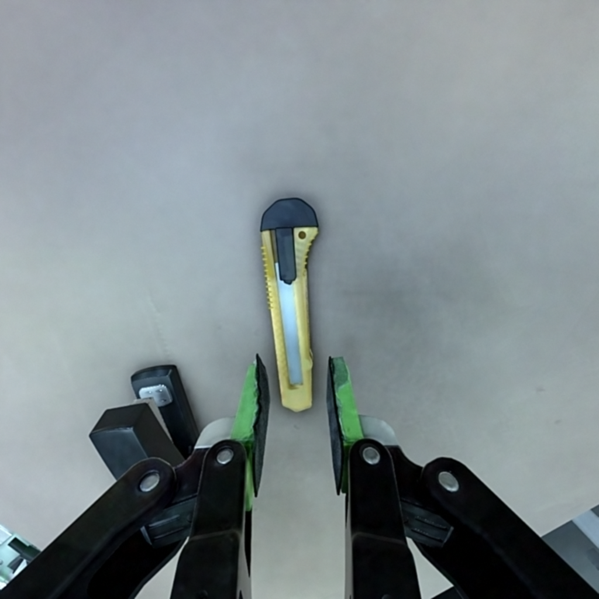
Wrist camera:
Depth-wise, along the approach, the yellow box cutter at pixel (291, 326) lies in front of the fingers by 6.1 cm.
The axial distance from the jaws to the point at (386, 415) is 5.4 cm.
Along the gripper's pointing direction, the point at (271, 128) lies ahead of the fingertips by 9.6 cm.
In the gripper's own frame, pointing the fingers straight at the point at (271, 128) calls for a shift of 1.6 cm left and 10.9 cm up.
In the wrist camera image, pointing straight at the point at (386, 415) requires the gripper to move down.
